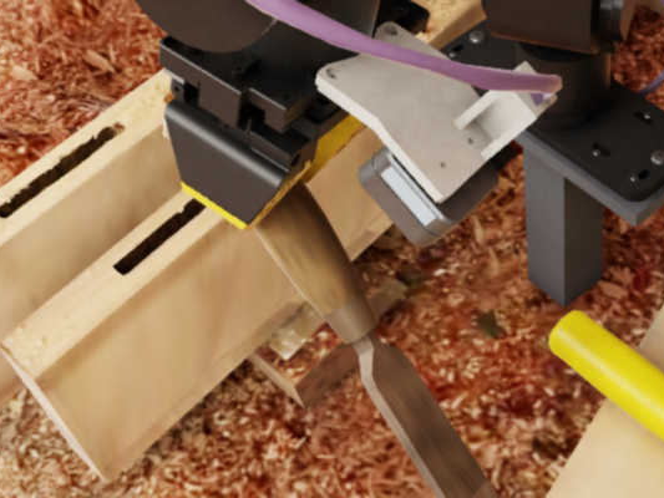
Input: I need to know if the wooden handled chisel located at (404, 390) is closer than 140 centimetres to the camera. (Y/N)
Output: Y.
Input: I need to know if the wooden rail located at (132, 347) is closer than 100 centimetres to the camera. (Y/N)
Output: Y.
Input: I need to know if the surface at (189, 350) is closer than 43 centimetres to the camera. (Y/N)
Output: N.
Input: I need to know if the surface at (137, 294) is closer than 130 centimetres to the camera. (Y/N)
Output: Y.
